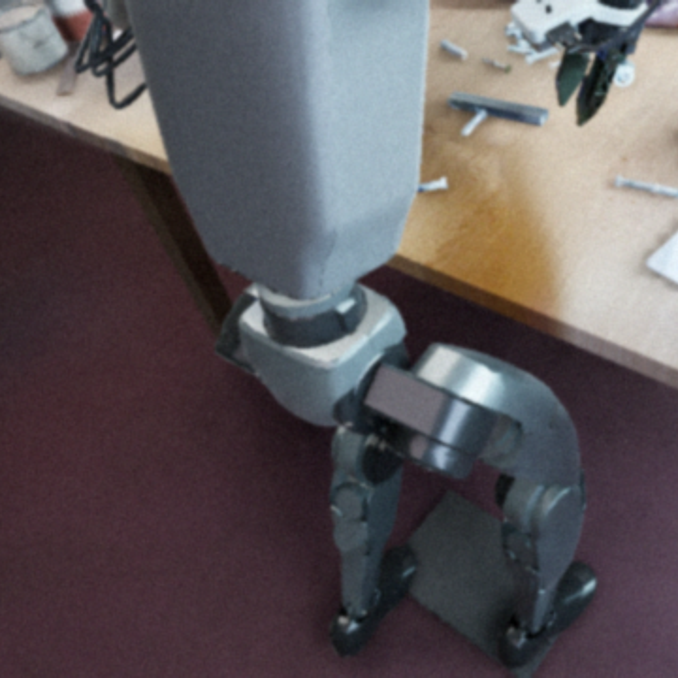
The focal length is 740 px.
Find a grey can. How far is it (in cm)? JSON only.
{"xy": [6, 27], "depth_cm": 104.6}
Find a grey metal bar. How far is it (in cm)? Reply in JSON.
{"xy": [515, 110], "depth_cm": 81.2}
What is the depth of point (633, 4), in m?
0.655
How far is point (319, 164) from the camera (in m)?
0.473
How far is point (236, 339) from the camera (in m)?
0.766
